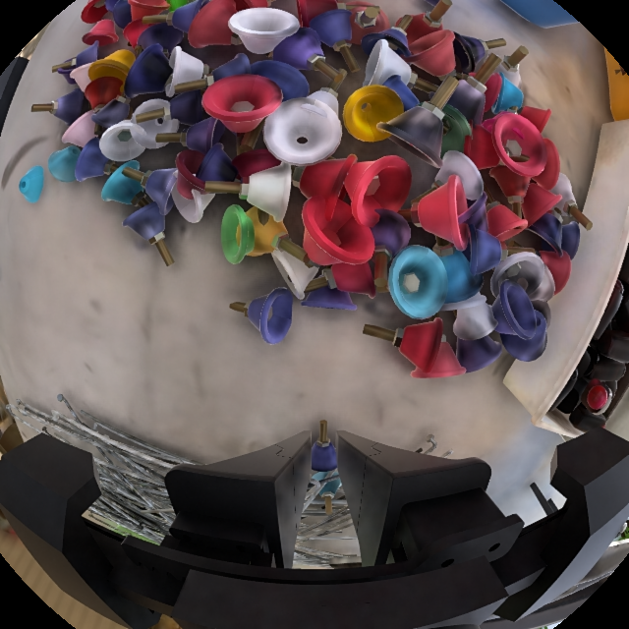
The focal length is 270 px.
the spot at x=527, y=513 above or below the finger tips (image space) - Below
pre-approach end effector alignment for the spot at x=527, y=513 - 27.3 centimeters right / 20.6 centimeters down
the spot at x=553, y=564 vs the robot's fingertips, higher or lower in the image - Lower
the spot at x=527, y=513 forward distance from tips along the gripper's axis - 6.8 centimeters
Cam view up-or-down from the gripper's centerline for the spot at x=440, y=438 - Down
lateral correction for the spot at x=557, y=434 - 21.2 centimeters right
